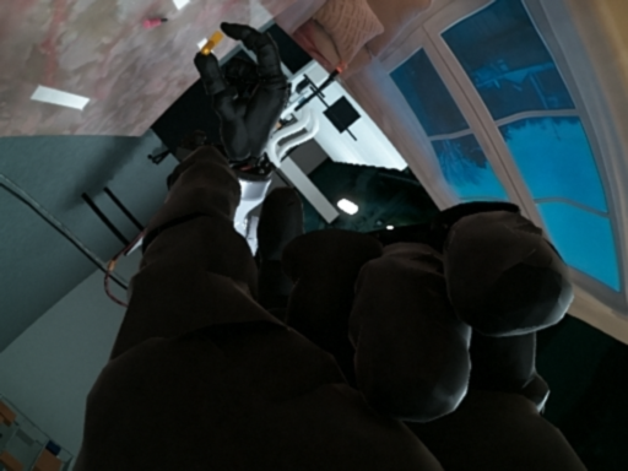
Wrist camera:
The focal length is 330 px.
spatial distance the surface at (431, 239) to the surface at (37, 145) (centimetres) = 206.8
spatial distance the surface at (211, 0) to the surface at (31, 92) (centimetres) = 31.6
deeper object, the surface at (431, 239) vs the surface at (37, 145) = surface at (37, 145)
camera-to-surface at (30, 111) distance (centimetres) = 27.3
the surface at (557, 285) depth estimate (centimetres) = 2.7
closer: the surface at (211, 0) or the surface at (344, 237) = surface at (344, 237)
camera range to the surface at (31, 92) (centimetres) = 25.1
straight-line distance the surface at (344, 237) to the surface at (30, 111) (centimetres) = 44.4
